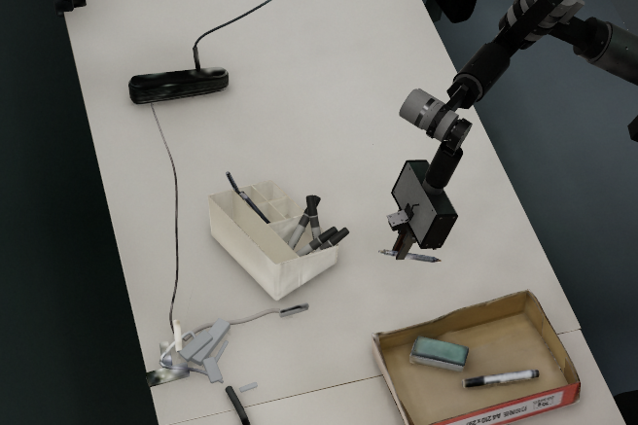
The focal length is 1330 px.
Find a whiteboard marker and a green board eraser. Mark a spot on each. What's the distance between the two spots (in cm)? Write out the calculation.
Whiteboard marker: at (513, 375), depth ≈ 252.7 cm
Green board eraser: at (420, 349), depth ≈ 253.8 cm
Difference across the image ≈ 18.3 cm
Depth difference = 253.8 - 252.7 = 1.1 cm
Straight-line distance = √(difference across the image² + depth difference²) = √(18.3² + 1.1²) = 18.3 cm
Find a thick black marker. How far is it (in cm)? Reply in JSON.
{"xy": [311, 207], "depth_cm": 267.5}
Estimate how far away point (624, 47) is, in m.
2.483
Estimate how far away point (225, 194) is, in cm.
268.8
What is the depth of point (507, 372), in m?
2.532
